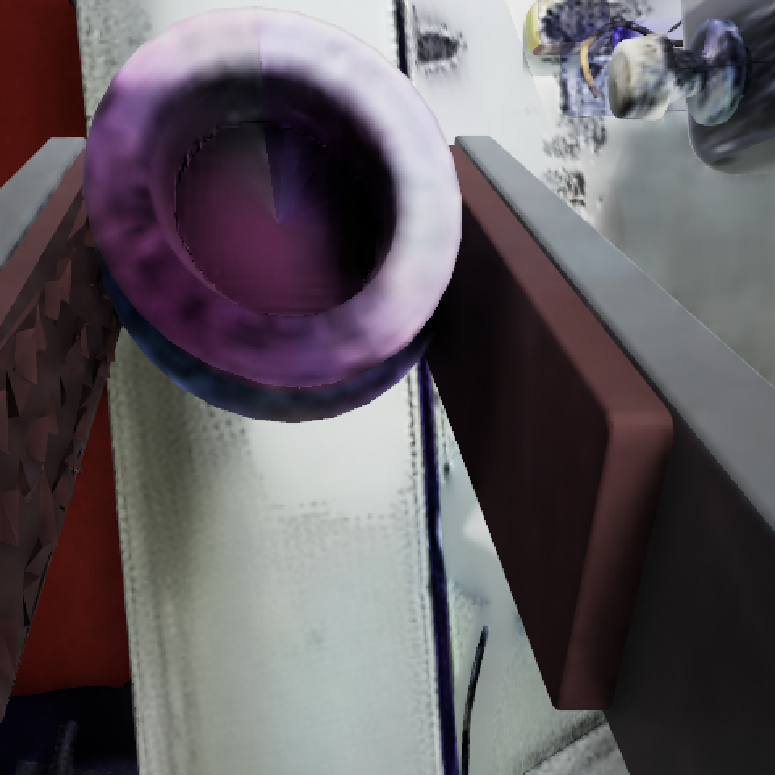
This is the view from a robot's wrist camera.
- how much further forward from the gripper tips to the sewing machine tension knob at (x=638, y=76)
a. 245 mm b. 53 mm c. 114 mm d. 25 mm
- c
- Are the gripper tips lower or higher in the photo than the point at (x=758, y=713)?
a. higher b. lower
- a
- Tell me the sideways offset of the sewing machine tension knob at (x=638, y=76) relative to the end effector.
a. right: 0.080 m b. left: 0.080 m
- a
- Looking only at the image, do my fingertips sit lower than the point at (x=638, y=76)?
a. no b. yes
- b
